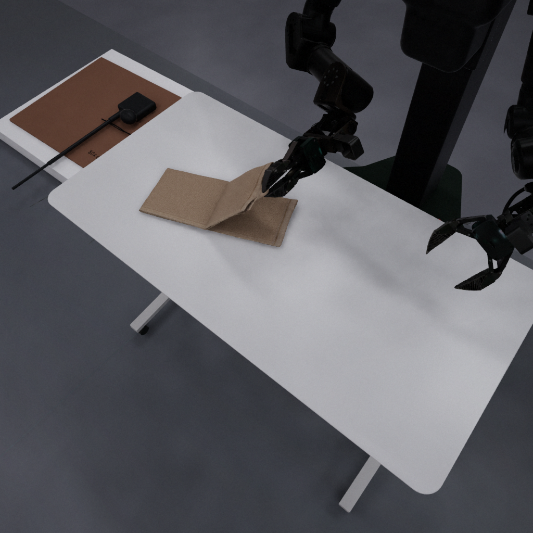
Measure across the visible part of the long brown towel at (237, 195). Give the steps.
Actual span ~ 38.8 cm
Endpoints: (160, 177), (294, 209)
Span in pixels = sqrt((294 - 160)**2 + (209 - 177)**2) = 138 px
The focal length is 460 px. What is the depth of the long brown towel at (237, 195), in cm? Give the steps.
Depth = focal length * actual span / span in pixels = 460 * 38.8 / 138 = 129.3 cm
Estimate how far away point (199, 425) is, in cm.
170.3
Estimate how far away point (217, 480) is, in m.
1.601
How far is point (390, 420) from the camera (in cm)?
92.4
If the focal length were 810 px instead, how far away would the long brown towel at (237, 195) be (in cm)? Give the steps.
Depth = focal length * actual span / span in pixels = 810 * 38.8 / 138 = 227.7 cm
